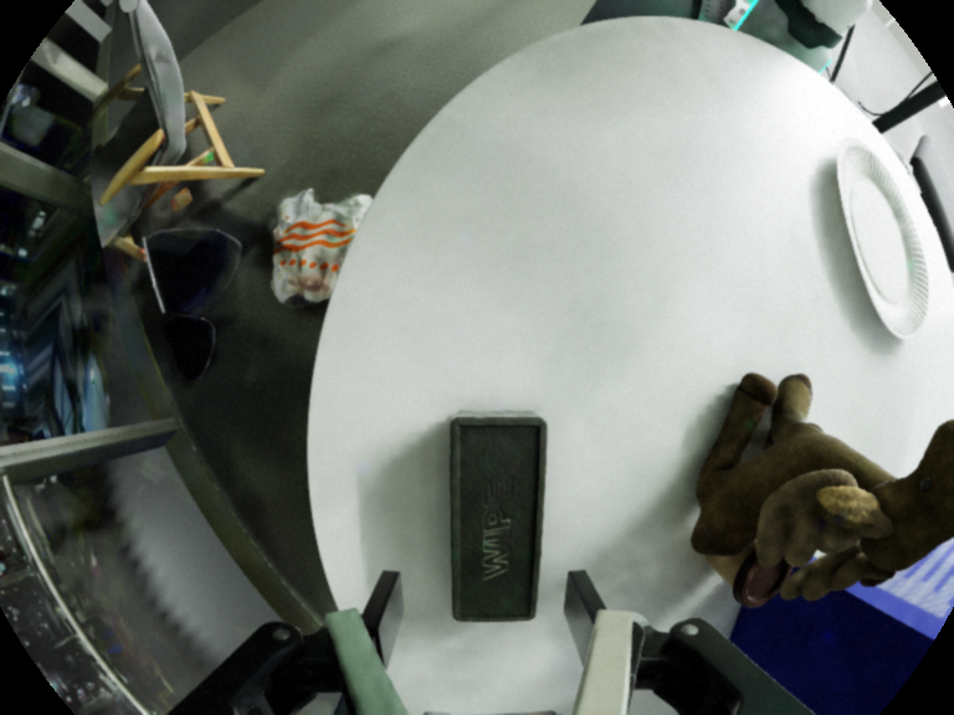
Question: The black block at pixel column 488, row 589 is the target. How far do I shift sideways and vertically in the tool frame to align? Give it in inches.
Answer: The gripper should go 0.1 inches to the right and 1.5 inches down.

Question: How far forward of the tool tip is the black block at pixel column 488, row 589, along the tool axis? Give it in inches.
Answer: Close to 2.0 inches.

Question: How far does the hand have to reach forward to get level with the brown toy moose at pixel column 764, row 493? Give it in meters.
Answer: 0.013 meters more.

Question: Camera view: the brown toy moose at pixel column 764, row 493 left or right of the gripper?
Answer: Looks like right.

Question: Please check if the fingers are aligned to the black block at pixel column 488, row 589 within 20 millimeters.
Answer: No.

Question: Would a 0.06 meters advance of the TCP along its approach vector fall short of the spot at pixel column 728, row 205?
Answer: Yes.

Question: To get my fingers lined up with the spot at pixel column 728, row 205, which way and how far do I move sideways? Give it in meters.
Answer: About 0.183 meters to the right, I think.

